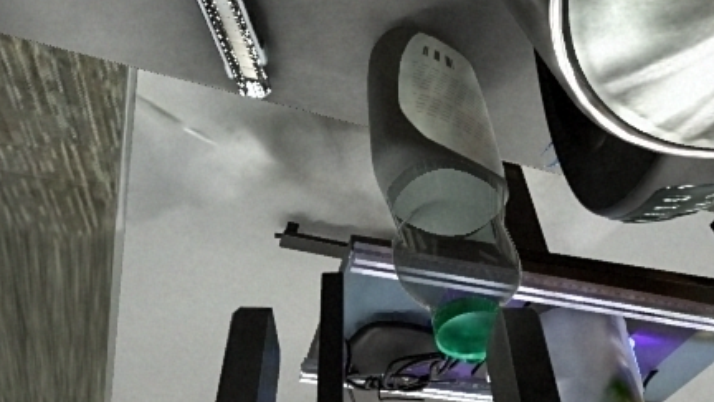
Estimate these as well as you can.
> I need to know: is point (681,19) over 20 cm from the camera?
nope
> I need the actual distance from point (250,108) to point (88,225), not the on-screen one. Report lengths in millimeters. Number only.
712
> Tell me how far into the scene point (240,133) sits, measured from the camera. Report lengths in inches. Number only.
61.2
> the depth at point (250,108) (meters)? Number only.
1.494
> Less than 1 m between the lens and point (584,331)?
yep
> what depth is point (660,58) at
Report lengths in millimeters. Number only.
127
